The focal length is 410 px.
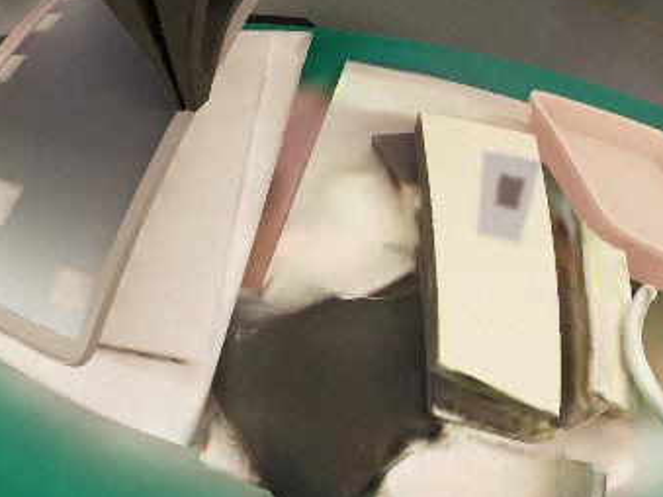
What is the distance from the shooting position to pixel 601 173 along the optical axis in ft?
0.750

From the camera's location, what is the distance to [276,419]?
0.605ft

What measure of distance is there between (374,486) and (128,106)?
0.219 metres

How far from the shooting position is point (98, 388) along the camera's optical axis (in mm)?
186

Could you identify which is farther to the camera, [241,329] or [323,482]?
[241,329]

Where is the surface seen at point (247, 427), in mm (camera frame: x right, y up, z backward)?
(-40, -89, -187)

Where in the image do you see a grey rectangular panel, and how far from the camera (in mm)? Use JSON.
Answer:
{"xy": [6, 157], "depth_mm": 154}

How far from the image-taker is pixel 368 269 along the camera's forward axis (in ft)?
0.751

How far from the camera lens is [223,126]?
0.264 meters

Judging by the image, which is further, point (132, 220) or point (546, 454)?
point (546, 454)

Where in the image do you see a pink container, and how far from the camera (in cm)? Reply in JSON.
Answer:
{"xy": [656, 196], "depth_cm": 22.2}

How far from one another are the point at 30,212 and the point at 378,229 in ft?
0.607

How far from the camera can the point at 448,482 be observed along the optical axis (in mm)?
180

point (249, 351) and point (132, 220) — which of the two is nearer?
point (132, 220)

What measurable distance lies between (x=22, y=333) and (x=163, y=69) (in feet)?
0.381

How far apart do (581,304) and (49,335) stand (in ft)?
0.841

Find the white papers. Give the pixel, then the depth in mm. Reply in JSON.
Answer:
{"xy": [345, 214], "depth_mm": 243}

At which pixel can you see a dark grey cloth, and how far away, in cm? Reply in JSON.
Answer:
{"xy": [347, 372], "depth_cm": 19.2}

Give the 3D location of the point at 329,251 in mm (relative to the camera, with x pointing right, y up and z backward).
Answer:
(-1, -2, -233)

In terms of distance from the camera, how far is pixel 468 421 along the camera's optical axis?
0.586 feet

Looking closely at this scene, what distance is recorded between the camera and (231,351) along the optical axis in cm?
20.0
